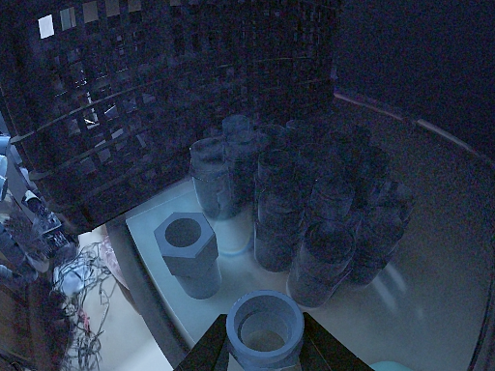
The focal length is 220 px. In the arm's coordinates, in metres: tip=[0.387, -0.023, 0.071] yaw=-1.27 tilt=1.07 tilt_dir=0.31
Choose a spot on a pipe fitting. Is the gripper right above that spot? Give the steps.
Pipe fitting: at (288, 204)
Spot straight below the gripper: (257, 338)
Error right in the picture: about 0.021 m
Error up in the picture: about 0.070 m
Picture right, in the arm's axes = (cos(yaw), sin(yaw)) = (cos(-1.27), sin(-1.27)) = (0.296, -0.955)
Picture up, in the arm's axes = (-sin(yaw), cos(yaw)) = (0.955, 0.296)
Move = error right * picture right + error up * picture up = 0.021 * (0.296, -0.955) + 0.070 * (0.955, 0.296) = (0.073, 0.001) m
Target = tip + move = (0.387, -0.023) + (0.073, 0.001) = (0.460, -0.022) m
Length of the move = sqrt(0.073^2 + 0.001^2) = 0.073 m
Lined up (within 0.02 m)? 0.073 >= 0.02, so no
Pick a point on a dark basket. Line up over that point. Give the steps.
Dark basket: at (37, 129)
Spot straight below the gripper: (257, 338)
Error right in the picture: about -0.155 m
Error up in the picture: about 0.081 m
Picture right, in the arm's axes = (cos(yaw), sin(yaw)) = (cos(-1.27), sin(-1.27)) = (0.296, -0.955)
Picture up, in the arm's axes = (-sin(yaw), cos(yaw)) = (0.955, 0.296)
Move = error right * picture right + error up * picture up = -0.155 * (0.296, -0.955) + 0.081 * (0.955, 0.296) = (0.031, 0.172) m
Target = tip + move = (0.387, -0.023) + (0.031, 0.172) = (0.418, 0.149) m
Length of the move = sqrt(0.031^2 + 0.172^2) = 0.175 m
Already lined up (within 0.02 m)? 0.175 >= 0.02, so no
